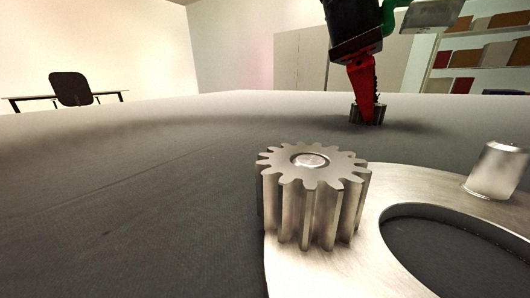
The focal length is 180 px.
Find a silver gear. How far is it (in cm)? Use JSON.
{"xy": [295, 190], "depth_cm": 6.0}
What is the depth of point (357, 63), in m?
0.211
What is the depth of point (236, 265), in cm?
6.7
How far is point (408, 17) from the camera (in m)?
0.184
